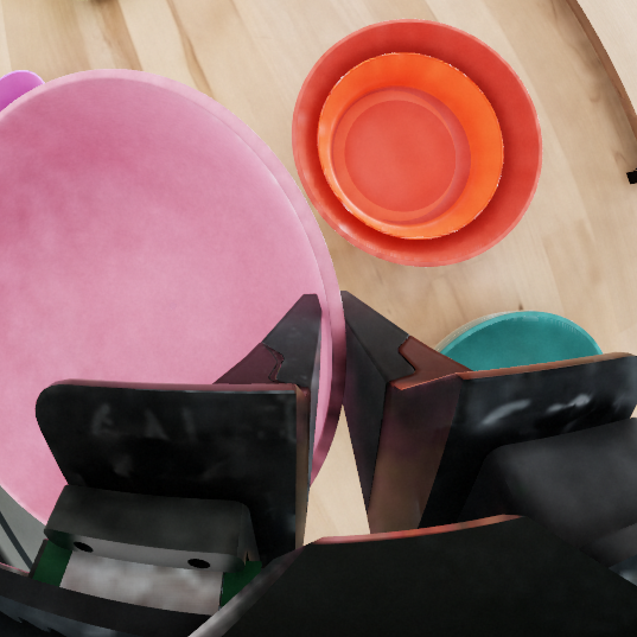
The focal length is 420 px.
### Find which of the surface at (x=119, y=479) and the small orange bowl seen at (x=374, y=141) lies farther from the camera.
small orange bowl seen at (x=374, y=141)

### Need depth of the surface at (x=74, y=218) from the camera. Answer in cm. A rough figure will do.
15

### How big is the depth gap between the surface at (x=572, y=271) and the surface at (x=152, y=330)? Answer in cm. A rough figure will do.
12

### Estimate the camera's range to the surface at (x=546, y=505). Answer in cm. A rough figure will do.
3

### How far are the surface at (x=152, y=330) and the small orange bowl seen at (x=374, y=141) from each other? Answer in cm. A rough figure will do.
20

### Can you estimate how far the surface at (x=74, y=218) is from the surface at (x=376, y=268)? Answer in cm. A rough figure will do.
21

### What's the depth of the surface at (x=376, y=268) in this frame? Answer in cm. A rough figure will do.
30

